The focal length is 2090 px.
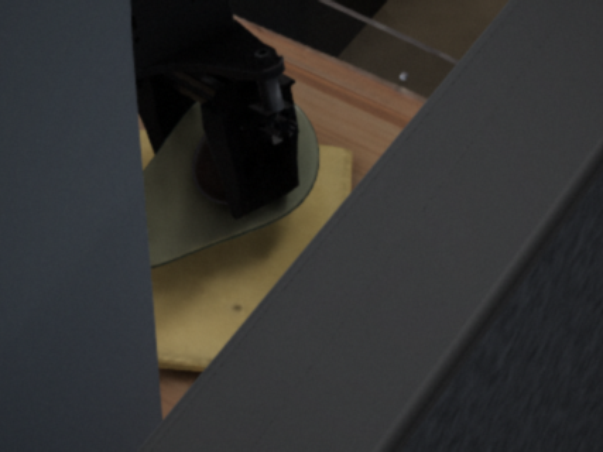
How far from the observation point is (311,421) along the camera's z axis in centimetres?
43.0

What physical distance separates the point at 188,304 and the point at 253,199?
0.04 meters

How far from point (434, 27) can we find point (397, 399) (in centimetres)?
118.8

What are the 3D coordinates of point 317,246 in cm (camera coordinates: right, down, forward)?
(0.3, 0.5, 46.2)

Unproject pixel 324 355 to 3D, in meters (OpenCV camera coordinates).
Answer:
(0.005, 0.027, 0.442)

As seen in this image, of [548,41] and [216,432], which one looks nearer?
[216,432]

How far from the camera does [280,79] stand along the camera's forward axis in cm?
70.8

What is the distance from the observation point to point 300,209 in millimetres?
776

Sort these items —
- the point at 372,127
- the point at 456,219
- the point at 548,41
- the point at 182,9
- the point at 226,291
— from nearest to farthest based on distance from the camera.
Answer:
1. the point at 456,219
2. the point at 548,41
3. the point at 182,9
4. the point at 226,291
5. the point at 372,127

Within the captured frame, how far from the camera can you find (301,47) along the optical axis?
84.4cm

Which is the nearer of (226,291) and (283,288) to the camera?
(283,288)

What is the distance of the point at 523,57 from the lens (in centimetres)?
50.4

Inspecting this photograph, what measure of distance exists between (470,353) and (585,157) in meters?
0.06

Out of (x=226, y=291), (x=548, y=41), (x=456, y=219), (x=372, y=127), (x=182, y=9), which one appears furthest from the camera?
(x=372, y=127)

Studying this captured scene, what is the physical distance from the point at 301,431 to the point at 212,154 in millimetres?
299

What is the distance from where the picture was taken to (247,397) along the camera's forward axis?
1.422 ft

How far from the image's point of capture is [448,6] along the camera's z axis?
1.62 m

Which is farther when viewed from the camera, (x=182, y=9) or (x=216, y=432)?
(x=182, y=9)

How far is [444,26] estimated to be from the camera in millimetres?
1607

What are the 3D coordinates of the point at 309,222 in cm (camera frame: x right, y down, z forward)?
(0.3, -0.1, 77.2)

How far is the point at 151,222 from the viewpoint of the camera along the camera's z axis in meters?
0.74

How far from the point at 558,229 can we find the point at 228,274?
0.956 feet

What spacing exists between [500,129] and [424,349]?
0.226 ft
